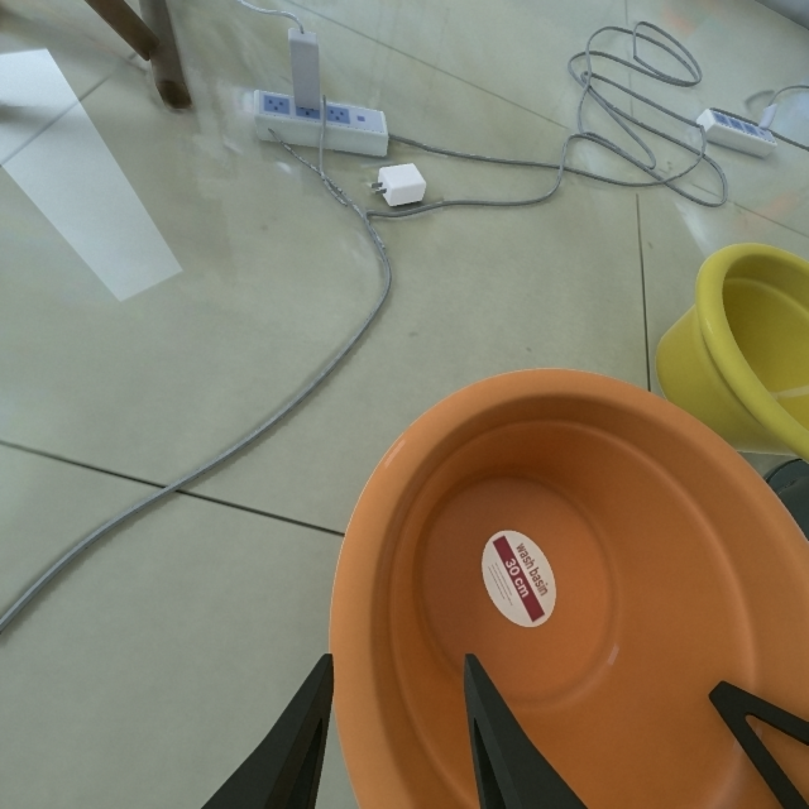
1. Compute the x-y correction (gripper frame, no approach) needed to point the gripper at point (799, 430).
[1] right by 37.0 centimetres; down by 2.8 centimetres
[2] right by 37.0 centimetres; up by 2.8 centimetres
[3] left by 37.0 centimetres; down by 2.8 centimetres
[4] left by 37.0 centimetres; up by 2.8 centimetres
2
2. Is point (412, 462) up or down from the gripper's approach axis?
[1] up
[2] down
1
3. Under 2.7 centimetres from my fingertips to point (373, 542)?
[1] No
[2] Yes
1
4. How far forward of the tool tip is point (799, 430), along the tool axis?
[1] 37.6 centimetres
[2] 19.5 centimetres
2
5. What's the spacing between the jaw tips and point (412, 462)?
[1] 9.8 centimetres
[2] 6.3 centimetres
1
